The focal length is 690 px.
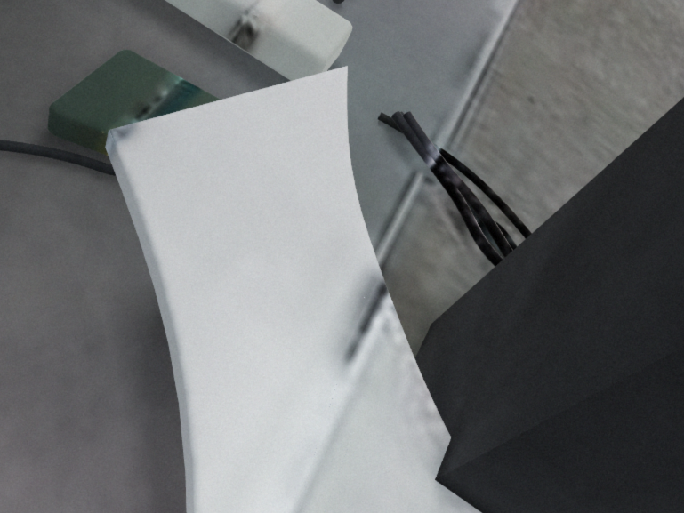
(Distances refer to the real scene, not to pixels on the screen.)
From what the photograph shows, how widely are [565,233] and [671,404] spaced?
0.126 meters

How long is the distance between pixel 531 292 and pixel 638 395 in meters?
0.106

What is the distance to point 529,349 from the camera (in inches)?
9.60

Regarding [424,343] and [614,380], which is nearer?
[614,380]

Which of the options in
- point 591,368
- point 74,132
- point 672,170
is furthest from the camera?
point 74,132

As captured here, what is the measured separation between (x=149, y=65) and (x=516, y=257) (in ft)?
0.793

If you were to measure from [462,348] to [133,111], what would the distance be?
0.730 feet

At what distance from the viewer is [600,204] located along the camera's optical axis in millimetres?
273

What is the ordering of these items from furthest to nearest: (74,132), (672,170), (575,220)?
(74,132), (575,220), (672,170)

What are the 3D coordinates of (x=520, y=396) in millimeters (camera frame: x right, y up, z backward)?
(57, -45, -225)

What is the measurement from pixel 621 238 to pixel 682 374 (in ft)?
0.248

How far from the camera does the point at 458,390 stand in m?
0.287

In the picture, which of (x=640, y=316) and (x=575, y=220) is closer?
(x=640, y=316)

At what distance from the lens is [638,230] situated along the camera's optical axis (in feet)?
0.735

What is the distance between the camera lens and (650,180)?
24.2cm

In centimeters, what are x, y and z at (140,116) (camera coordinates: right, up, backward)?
(-11.4, 8.0, -38.4)

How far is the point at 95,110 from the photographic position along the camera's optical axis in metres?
0.373

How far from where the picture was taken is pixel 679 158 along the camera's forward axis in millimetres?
231

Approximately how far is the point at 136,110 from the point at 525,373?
0.263 metres

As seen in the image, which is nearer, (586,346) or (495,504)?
(586,346)

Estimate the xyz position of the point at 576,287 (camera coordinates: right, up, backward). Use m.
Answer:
(0.080, -0.011, -0.241)

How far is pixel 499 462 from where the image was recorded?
0.223 meters

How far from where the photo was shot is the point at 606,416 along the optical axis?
187mm
